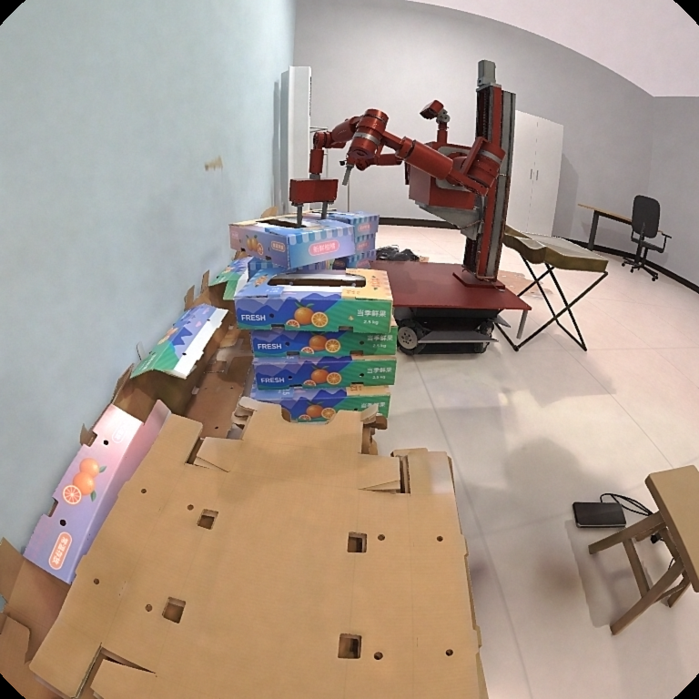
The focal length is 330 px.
> So how far away from us is the cardboard @ (279, 623) in this picture? Report lengths in inches.
13.2 inches
> Between the surface at (95, 573) and the black flat box @ (606, 512), which is nearer the lens?
the surface at (95, 573)
> Give me the depth of the folding furniture @ (565, 260). Report lengths in inches.
41.9 inches
> Find the depth of the surface at (440, 693). Report lengths in inches.
9.6 inches
> How far back from the lens is the surface at (264, 643)? Report lengths in inches.
12.0 inches
> The surface at (261, 296) and the surface at (461, 626): which of them is farther from the lens?
the surface at (261, 296)
> depth from camera for the surface at (100, 613)
Report lengths in inches.
10.5 inches
> Checking: how far is the cardboard @ (279, 623) from the surface at (461, 626)? Report lengths in inches.
10.1 inches
